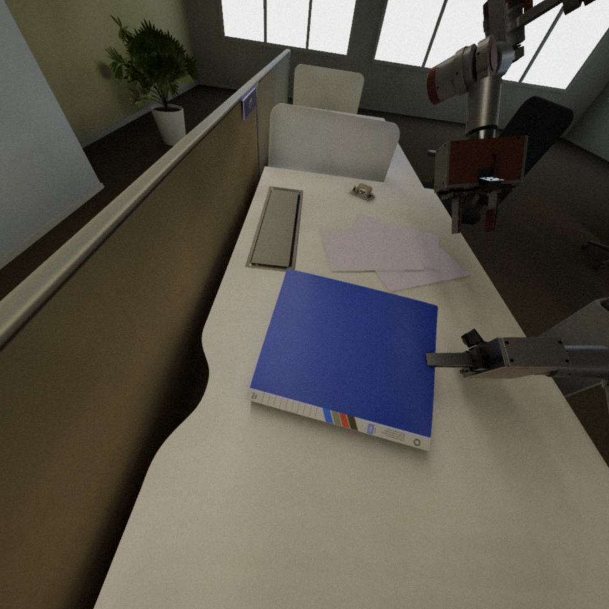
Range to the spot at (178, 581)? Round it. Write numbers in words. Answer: Thirty-one centimetres
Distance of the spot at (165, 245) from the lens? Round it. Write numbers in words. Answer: Forty-two centimetres
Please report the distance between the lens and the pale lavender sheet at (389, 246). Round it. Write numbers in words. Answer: Eighty-one centimetres
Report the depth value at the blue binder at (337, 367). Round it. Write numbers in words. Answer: Forty-four centimetres
